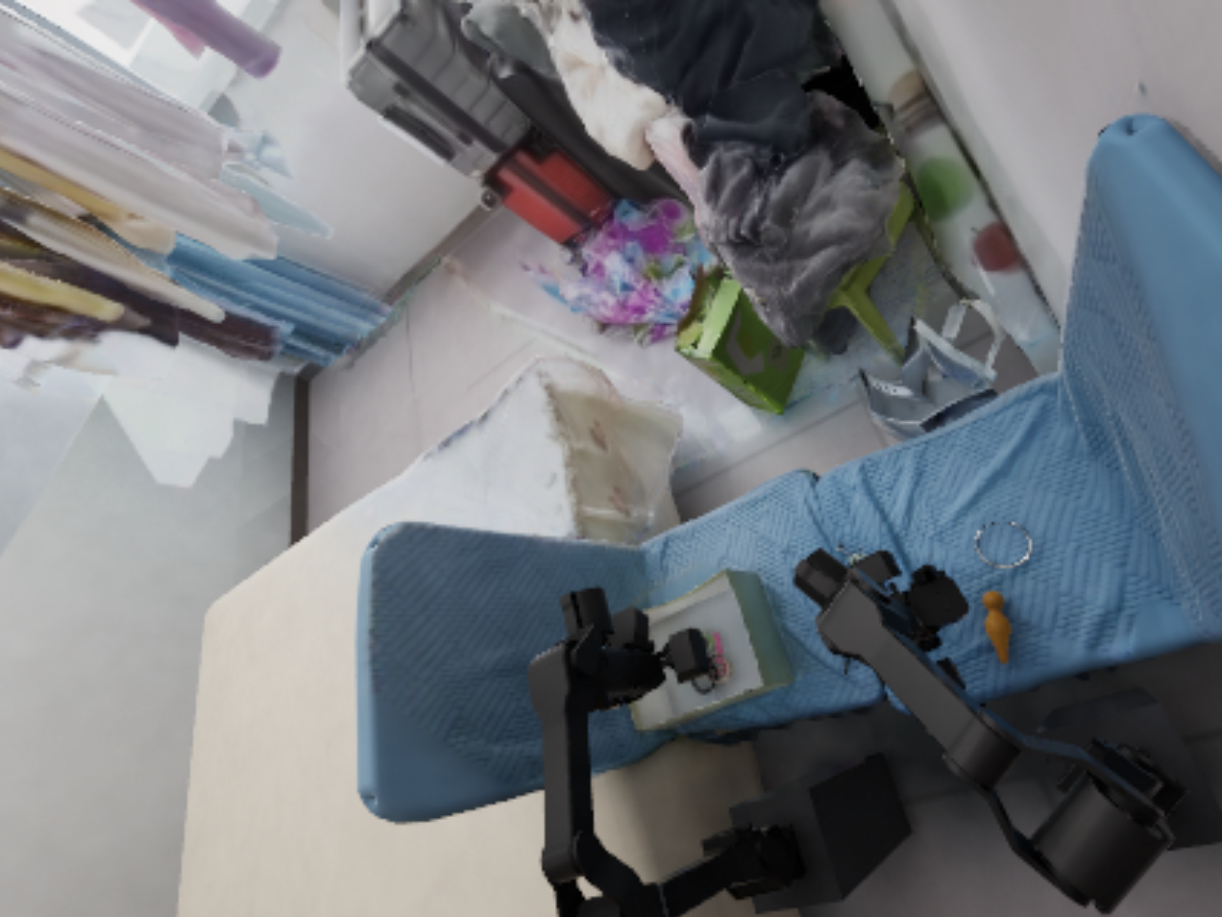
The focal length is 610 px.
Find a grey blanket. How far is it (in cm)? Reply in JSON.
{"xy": [819, 209], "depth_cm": 97.0}
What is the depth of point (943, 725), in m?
0.475
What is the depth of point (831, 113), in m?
1.003
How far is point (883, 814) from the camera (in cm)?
108.0
